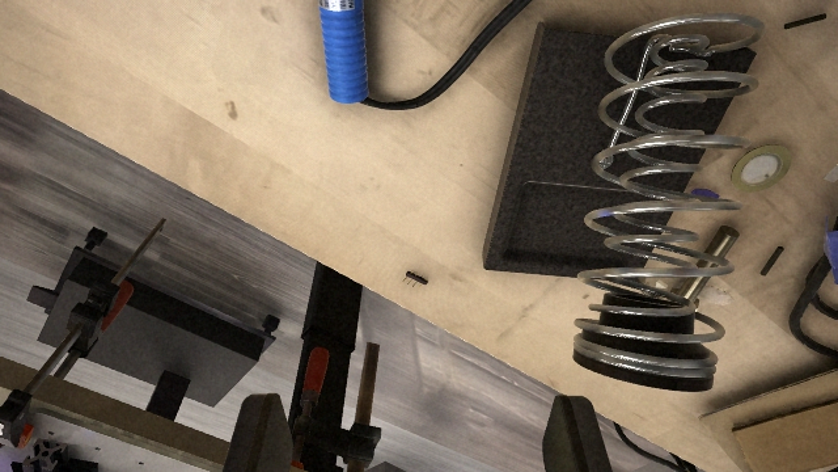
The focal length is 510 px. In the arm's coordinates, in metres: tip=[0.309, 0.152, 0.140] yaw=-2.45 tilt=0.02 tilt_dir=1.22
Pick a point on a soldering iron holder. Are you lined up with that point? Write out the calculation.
Soldering iron holder: pixel (572, 205)
Going straight down, the gripper lands at: (424, 93)
Gap right in the picture: about 0.073 m
Gap up in the picture: about -0.053 m
Picture right, in the arm's axes = (cos(yaw), sin(yaw)) = (cos(-2.45), sin(-2.45)) = (-0.770, -0.638)
Picture up, in the arm's axes = (-sin(yaw), cos(yaw)) = (0.638, -0.770)
Move = gap right * picture right + gap up * picture up = 0.073 * (-0.770, -0.638) + (-0.053) * (0.638, -0.770) = (-0.090, -0.006) m
New position = tip + move = (0.309, 0.152) + (-0.090, -0.006) = (0.219, 0.146) m
Distance to move = sqrt((-0.090)^2 + (-0.006)^2) = 0.090 m
Lined up (within 0.02 m)? 0.090 >= 0.02, so no
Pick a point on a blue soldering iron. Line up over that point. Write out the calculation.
Blue soldering iron: pixel (339, 60)
Going straight down, the gripper lands at: (424, 93)
Gap right in the picture: about -0.033 m
Gap up in the picture: about 0.020 m
Picture right, in the arm's axes = (cos(yaw), sin(yaw)) = (cos(-2.45), sin(-2.45)) = (-0.770, -0.638)
Picture up, in the arm's axes = (-sin(yaw), cos(yaw)) = (0.638, -0.770)
Move = gap right * picture right + gap up * picture up = -0.033 * (-0.770, -0.638) + 0.020 * (0.638, -0.770) = (0.038, 0.006) m
New position = tip + move = (0.309, 0.152) + (0.038, 0.006) = (0.347, 0.158) m
Distance to move = sqrt(0.038^2 + 0.006^2) = 0.038 m
Lined up before moving (within 0.02 m)? 0.038 >= 0.02, so no
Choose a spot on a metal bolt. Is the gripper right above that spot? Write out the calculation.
Metal bolt: pixel (724, 239)
Going straight down, the gripper lands at: (424, 93)
Gap right in the picture: about 0.156 m
Gap up in the picture: about -0.076 m
Picture right, in the arm's axes = (cos(yaw), sin(yaw)) = (cos(-2.45), sin(-2.45)) = (-0.770, -0.638)
Picture up, in the arm's axes = (-sin(yaw), cos(yaw)) = (0.638, -0.770)
Move = gap right * picture right + gap up * picture up = 0.156 * (-0.770, -0.638) + (-0.076) * (0.638, -0.770) = (-0.169, -0.041) m
New position = tip + move = (0.309, 0.152) + (-0.169, -0.041) = (0.140, 0.111) m
Distance to move = sqrt((-0.169)^2 + (-0.041)^2) = 0.174 m
Lined up (within 0.02 m)? 0.174 >= 0.02, so no
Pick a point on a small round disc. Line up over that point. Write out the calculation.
Small round disc: pixel (771, 163)
Going straight down, the gripper lands at: (424, 93)
Gap right in the picture: about 0.166 m
Gap up in the picture: about -0.033 m
Picture right, in the arm's axes = (cos(yaw), sin(yaw)) = (cos(-2.45), sin(-2.45)) = (-0.770, -0.638)
Picture up, in the arm's axes = (-sin(yaw), cos(yaw)) = (0.638, -0.770)
Move = gap right * picture right + gap up * picture up = 0.166 * (-0.770, -0.638) + (-0.033) * (0.638, -0.770) = (-0.149, -0.080) m
New position = tip + move = (0.309, 0.152) + (-0.149, -0.080) = (0.160, 0.072) m
Distance to move = sqrt((-0.149)^2 + (-0.080)^2) = 0.169 m
Lined up before moving (within 0.02 m)? 0.169 >= 0.02, so no
